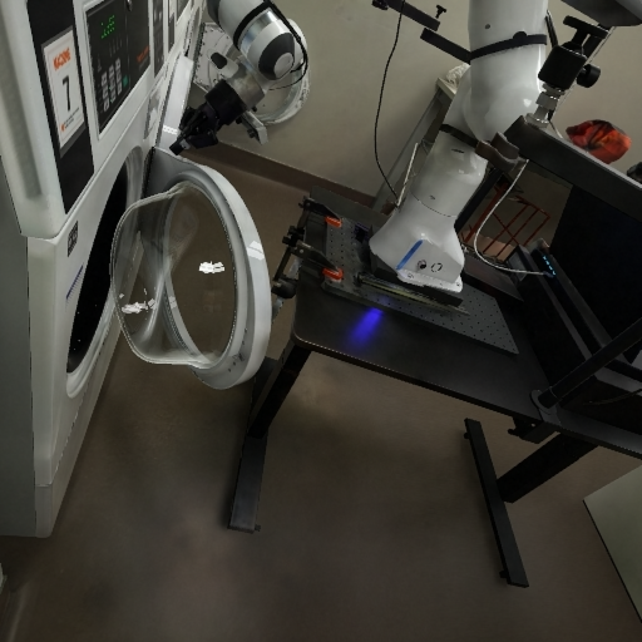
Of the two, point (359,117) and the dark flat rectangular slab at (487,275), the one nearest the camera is the dark flat rectangular slab at (487,275).
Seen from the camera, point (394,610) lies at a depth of 47.6in.
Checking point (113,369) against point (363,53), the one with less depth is point (113,369).
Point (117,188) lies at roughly 37.6in from the camera.
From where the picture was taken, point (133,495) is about 45.0in away.
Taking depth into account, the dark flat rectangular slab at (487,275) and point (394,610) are 37.6in apart.
